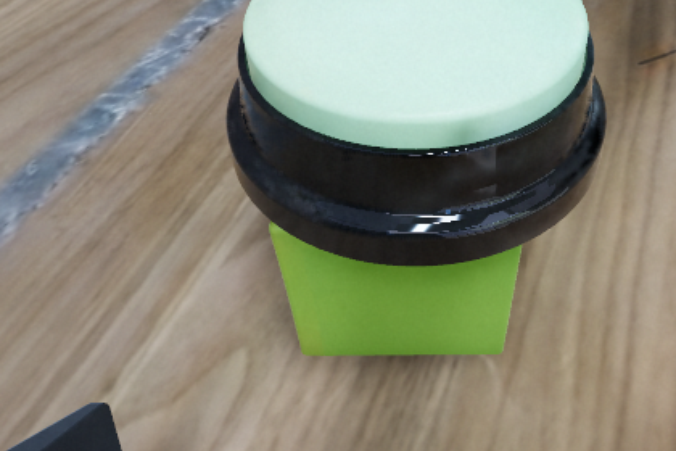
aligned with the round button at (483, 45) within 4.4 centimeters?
No

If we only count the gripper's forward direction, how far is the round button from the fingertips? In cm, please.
4.0 centimeters

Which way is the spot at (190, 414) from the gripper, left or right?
Left

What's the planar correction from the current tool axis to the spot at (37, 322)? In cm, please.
Left by 10.6 centimeters / down by 2.9 centimeters

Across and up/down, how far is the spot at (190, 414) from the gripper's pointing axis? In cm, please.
Left by 5.6 centimeters / down by 3.9 centimeters

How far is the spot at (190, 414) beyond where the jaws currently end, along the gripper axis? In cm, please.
4.4 centimeters

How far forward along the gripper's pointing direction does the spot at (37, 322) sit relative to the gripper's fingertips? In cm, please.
7.0 centimeters

